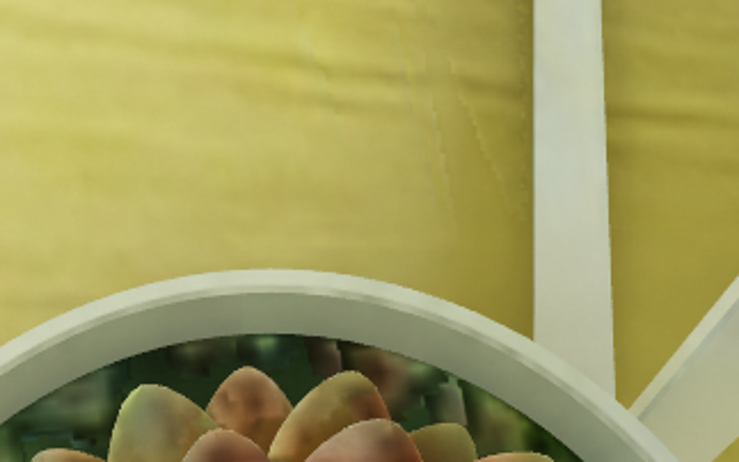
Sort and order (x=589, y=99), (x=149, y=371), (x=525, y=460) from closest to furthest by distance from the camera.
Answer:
1. (x=525, y=460)
2. (x=149, y=371)
3. (x=589, y=99)

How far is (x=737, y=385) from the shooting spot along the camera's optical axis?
0.123 metres

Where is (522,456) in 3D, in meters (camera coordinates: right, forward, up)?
(0.012, 0.097, -0.018)

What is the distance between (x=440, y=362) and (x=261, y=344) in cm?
2.0

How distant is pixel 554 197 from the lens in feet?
0.649

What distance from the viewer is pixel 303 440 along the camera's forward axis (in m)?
0.105

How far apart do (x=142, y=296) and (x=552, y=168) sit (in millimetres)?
106

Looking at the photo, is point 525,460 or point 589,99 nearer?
point 525,460

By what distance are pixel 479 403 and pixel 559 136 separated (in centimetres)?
8.7

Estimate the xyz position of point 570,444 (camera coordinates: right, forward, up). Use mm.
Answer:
(21, 123, -22)

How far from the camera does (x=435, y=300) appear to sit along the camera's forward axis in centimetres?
11.3

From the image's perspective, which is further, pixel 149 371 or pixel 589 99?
pixel 589 99

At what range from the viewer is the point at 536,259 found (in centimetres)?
19.3

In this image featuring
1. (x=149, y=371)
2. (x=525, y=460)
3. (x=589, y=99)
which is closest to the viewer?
(x=525, y=460)

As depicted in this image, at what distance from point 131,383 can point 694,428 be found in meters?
0.063

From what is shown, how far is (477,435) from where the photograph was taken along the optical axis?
0.125 meters

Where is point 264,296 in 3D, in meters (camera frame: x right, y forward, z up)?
(-0.011, 0.114, -0.006)

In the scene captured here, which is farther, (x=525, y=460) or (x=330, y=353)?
(x=330, y=353)

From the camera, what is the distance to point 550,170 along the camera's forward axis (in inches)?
7.87

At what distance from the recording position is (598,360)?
7.33 inches

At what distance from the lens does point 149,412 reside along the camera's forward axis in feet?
0.333

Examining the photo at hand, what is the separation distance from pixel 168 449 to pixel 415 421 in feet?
0.104
